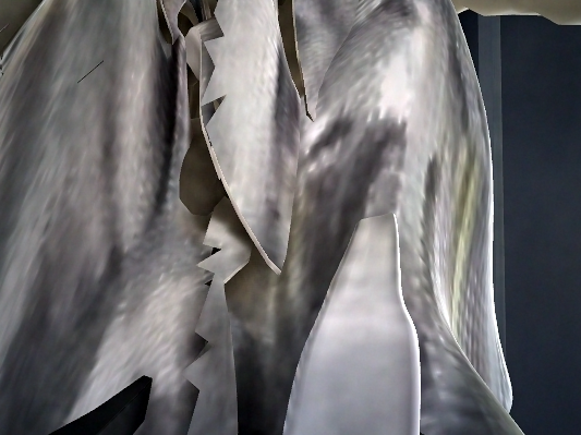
What's the left/right, up/down, in/out move that gets the jaws onto the surface at (257, 263)? Right: 0.2 in; up: 1.4 in; forward: 0.7 in.
Moving forward 4.2 in along where it's aimed, does the hand stay short of the surface at (450, 154)? No.
Operator check: the surface at (450, 154) left or right of TCP? Right.
How far is the surface at (367, 33) displaced sideways from the gripper fingers? Right: 2.0 in.
Up or down, and how much, to bring the fingers in line with the surface at (367, 33) in the wrist camera picture? Up: 4.9 in.
Tell me how much farther the gripper must advance to line up with the surface at (367, 33). Approx. 2.2 in.
